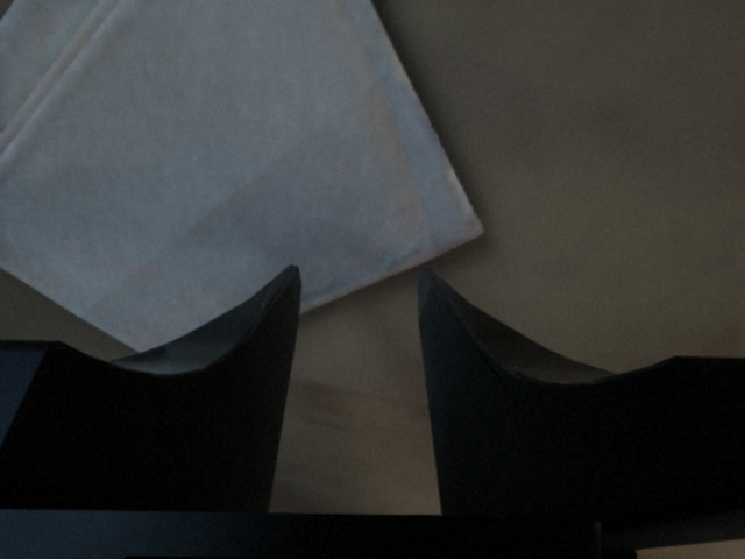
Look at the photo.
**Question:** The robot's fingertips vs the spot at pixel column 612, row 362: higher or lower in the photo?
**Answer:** The robot's fingertips are higher in the photo.

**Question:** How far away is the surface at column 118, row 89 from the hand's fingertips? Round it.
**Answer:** The fingertips are 8 cm from the surface at column 118, row 89.

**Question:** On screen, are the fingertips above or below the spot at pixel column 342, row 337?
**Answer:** In the image, the fingertips are above the spot at pixel column 342, row 337.

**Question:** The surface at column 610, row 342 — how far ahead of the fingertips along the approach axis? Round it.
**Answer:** Approximately 1 cm.

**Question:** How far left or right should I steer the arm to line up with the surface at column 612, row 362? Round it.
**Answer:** Around 12 cm to the right.

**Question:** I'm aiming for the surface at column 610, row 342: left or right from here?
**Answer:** I'd say right.

